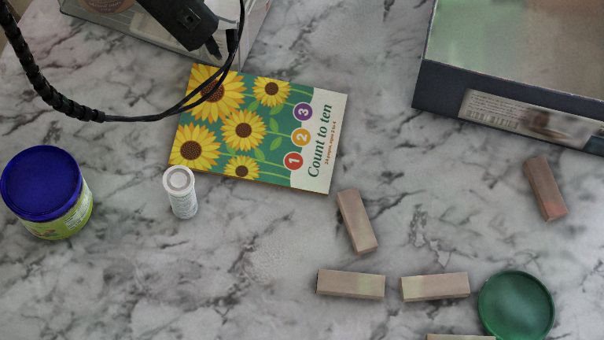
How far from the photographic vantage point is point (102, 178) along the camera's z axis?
1.007 meters

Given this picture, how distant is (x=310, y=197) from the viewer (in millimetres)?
1009

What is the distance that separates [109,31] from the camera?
3.555 ft

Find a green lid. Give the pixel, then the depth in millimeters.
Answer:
(509, 317), 958 millimeters

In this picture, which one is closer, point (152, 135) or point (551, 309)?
point (551, 309)

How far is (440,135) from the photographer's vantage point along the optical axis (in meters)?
1.046

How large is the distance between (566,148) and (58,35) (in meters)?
0.641

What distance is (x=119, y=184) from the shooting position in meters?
1.005

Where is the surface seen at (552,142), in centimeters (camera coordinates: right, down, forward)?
(30.3, -3.3, 104.4)

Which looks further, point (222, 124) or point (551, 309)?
point (222, 124)

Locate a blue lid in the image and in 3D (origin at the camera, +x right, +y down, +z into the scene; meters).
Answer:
(34,183), at (-0.289, 0.015, 0.932)

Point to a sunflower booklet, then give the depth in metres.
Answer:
(264, 131), 1.027 metres

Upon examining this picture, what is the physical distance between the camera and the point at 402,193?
1016 millimetres

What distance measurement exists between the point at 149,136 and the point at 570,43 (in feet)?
1.776

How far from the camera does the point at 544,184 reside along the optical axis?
1010mm

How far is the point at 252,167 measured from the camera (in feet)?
3.319

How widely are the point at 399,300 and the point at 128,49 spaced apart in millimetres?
452

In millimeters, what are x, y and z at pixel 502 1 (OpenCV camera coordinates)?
(260, -219, 1121)

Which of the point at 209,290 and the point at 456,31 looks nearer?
the point at 209,290

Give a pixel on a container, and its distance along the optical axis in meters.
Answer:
[62, 230], 0.952 meters

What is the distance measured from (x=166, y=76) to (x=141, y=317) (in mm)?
299
